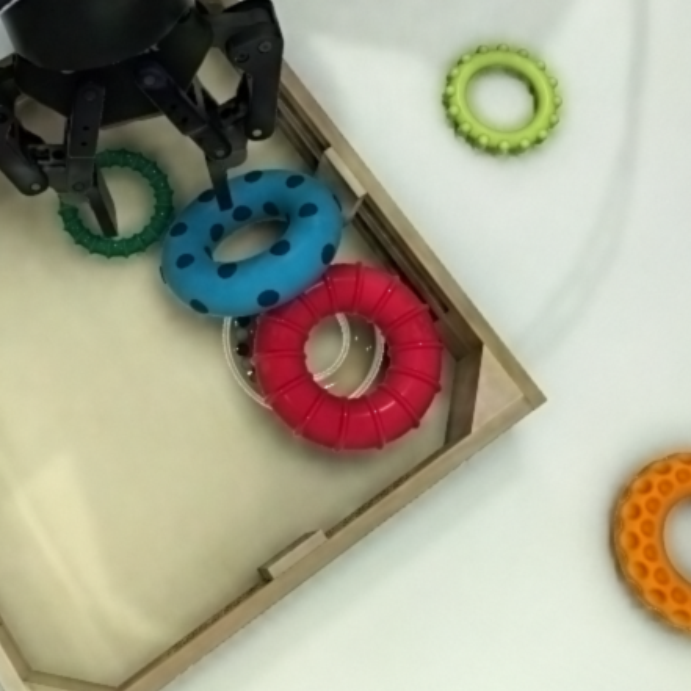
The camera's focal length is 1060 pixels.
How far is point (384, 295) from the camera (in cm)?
52.3
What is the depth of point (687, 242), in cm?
59.5
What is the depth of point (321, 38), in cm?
62.7
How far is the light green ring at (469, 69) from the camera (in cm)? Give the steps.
True span ≈ 6.2 cm
Opposite edges: (457, 67), (546, 131)
Span in pixels = √((546 - 457)² + (131 - 67)²) = 110 px
Depth = focal length × true span / span in pixels = 1060 × 6.2 / 110 = 59.7 cm
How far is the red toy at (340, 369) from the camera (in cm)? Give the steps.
True span ≈ 9.3 cm
Opposite edges: (277, 415), (429, 307)
Span in pixels = √((429 - 277)² + (415 - 307)²) = 186 px
Depth = focal length × true span / span in pixels = 1060 × 9.3 / 186 = 53.0 cm
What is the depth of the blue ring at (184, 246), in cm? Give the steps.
True span ≈ 9.5 cm
Opposite edges: (167, 285), (338, 200)
Span in pixels = √((338 - 167)² + (285 - 200)²) = 191 px
Depth = focal length × true span / span in pixels = 1060 × 9.5 / 191 = 52.7 cm
